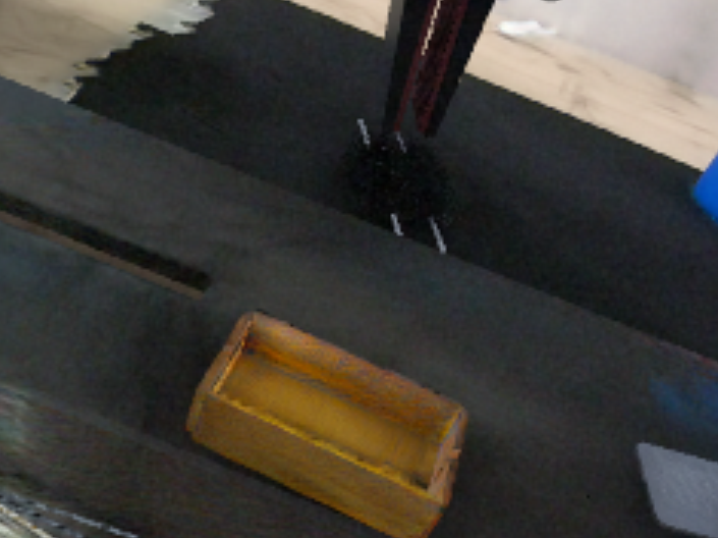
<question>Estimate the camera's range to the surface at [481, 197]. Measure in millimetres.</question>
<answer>356</answer>
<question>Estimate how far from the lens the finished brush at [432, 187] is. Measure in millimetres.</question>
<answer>319</answer>
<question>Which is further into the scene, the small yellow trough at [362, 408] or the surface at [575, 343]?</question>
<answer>surface at [575, 343]</answer>
